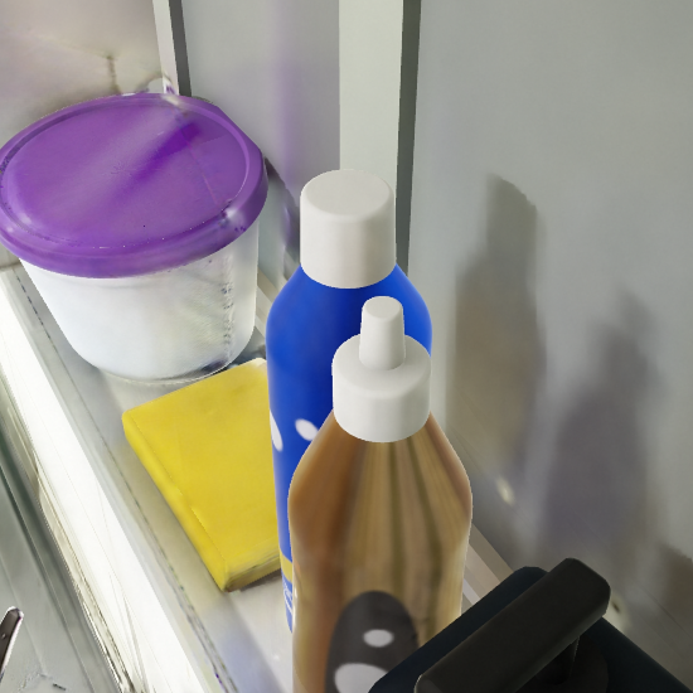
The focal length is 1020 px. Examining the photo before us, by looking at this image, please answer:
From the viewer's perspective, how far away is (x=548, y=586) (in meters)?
0.231

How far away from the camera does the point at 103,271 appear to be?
472mm

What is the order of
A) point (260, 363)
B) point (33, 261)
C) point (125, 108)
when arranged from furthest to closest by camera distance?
point (125, 108), point (260, 363), point (33, 261)

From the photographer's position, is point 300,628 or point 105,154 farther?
point 105,154

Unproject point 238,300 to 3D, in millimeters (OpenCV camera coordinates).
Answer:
(-56, -24, 533)

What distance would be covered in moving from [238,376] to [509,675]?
0.331 m

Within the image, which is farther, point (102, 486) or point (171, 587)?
point (102, 486)

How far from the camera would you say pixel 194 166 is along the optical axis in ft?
1.715

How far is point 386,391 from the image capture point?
0.256 meters

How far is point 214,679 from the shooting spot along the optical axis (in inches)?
16.56

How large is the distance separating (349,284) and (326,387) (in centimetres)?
3.4

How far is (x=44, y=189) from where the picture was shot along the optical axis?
20.40 inches

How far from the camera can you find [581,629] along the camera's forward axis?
0.749ft

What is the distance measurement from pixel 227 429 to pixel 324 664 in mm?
197

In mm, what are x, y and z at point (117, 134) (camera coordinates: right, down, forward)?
(-124, -115, 553)

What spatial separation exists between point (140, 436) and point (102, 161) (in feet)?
0.482

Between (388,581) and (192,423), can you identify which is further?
(192,423)

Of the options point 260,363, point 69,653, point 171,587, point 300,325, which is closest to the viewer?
point 300,325

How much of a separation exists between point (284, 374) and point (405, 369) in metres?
0.074

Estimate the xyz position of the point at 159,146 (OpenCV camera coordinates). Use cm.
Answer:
(-9.9, -10.6, 54.0)

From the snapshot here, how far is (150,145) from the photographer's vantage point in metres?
0.542

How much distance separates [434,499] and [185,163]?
30.2 centimetres

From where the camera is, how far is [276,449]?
358mm
